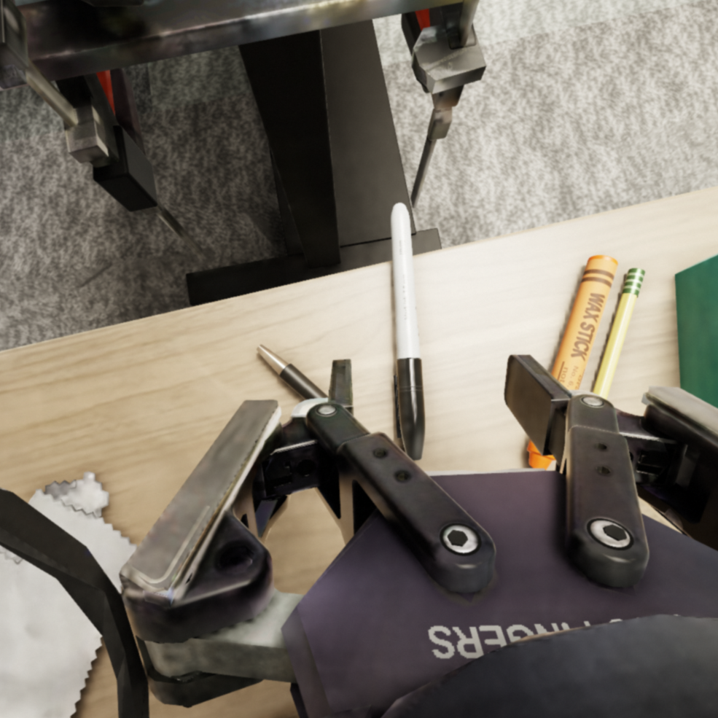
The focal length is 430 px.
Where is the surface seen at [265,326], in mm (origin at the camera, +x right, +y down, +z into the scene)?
(-51, -17, 231)

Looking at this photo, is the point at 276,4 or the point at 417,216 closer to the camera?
the point at 276,4

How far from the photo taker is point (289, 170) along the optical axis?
0.575 m

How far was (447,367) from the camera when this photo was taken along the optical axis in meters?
0.229

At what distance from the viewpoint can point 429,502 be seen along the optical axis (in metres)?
0.080

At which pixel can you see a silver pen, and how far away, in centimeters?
(290, 372), 21.9 centimeters

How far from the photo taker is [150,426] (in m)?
0.224

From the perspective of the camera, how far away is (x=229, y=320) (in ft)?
0.760

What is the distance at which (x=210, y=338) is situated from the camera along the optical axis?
230mm

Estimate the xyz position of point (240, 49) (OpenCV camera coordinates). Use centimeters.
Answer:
(-10.6, -27.6, 38.2)

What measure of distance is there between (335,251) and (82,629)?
0.776 metres

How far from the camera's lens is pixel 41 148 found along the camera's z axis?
104.2 centimetres

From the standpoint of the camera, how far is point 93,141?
27.2 cm

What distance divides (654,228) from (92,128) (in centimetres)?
34.5

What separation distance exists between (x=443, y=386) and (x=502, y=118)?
1.072 meters

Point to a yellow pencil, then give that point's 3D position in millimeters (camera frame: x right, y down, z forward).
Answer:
(631, 290), at (144, -36, 227)

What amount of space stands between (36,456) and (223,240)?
872 millimetres

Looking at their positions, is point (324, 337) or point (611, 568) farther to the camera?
point (324, 337)

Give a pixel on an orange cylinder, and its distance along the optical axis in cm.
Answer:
(587, 316), 21.8 cm

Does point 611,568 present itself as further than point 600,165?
No
